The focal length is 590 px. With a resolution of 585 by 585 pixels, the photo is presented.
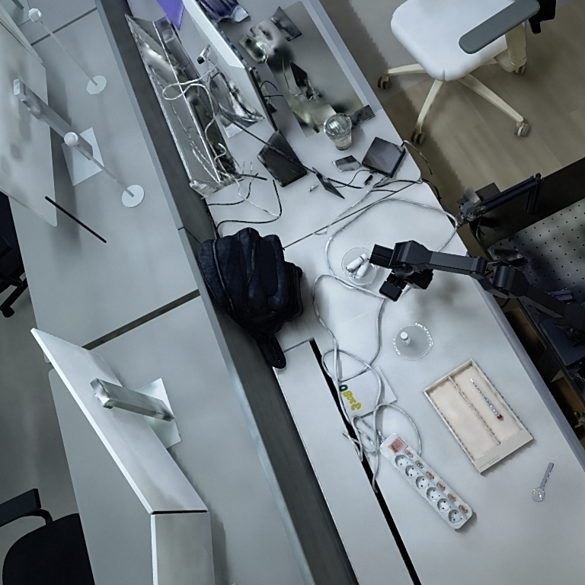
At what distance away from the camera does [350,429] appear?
1.975 m

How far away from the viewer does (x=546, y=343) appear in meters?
1.791

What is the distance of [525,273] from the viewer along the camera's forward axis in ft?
6.061

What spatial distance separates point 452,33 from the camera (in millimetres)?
2570

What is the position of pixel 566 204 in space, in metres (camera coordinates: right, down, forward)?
(0.882, -0.283, 1.910)

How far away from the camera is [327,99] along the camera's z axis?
7.533ft

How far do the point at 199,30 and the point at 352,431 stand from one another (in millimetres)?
1535

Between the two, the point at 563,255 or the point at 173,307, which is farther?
the point at 173,307

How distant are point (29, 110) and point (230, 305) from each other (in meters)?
1.174

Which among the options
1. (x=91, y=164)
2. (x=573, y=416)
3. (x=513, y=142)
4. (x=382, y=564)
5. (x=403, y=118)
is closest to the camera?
(x=382, y=564)

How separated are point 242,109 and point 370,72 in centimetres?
107.6

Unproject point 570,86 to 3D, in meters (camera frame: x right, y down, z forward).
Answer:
(1.328, -0.983, 2.829)

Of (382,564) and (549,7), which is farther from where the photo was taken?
(549,7)

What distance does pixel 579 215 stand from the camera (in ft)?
6.108

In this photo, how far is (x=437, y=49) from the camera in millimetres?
2565

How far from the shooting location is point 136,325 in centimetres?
303.0

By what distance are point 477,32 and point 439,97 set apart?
2.479ft
